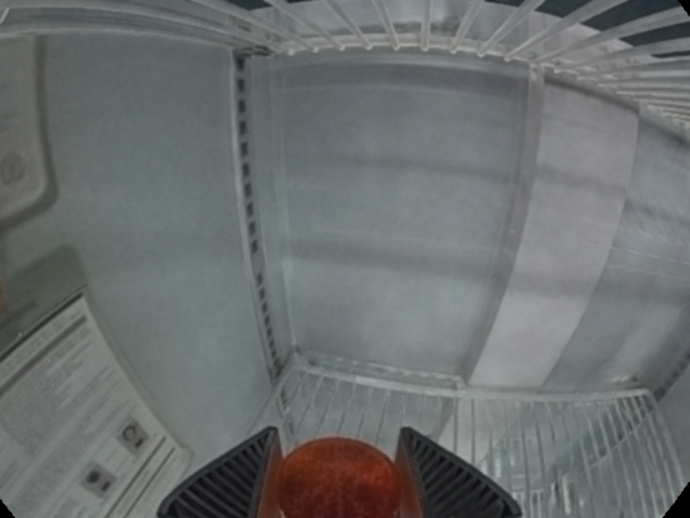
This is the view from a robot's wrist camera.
The camera is separated from point (61,302) by 71 mm.
The camera's distance to point (125,458) is greater than its distance to point (440,497) by 41 mm.
The range from the camera to point (34,334) is 57 mm.
Between point (90,332) and point (158,502), the one lying at greater depth is point (158,502).
As the crow flies, point (90,332) to point (34,334) is 28 mm.
The Euclidean distance from point (61,302) to point (68,369) measures 28 mm.
Point (68,369) sits 71 mm from the camera.
